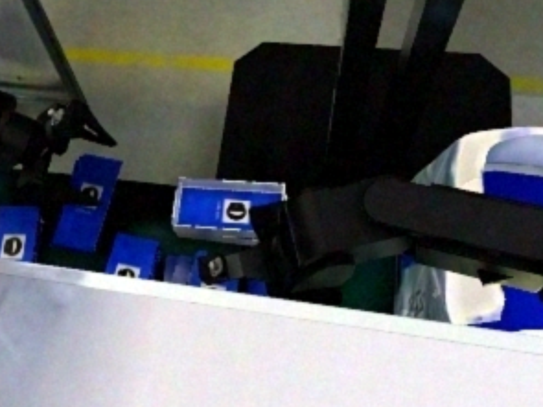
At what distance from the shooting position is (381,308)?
878mm

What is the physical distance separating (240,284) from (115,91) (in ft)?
3.64

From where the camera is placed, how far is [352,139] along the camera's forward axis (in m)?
1.26

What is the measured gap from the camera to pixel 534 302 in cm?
87.8

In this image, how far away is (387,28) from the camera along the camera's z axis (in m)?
1.89

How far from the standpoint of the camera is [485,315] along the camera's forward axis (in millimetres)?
716

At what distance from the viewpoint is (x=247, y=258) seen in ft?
2.21

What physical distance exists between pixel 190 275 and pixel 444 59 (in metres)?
0.94

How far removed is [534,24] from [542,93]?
210mm

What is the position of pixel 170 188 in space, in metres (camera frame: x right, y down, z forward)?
(-0.146, -0.021, 0.940)

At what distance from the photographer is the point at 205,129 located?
178.1 centimetres

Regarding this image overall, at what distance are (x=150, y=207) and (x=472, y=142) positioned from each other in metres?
0.43

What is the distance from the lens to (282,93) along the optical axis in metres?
1.53

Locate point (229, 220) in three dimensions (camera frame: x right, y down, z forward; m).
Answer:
(-0.058, 0.022, 0.889)

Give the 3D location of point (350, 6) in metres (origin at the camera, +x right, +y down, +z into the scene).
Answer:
(0.104, -0.266, 0.904)

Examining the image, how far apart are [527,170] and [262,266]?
449mm

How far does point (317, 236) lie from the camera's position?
1.926 feet
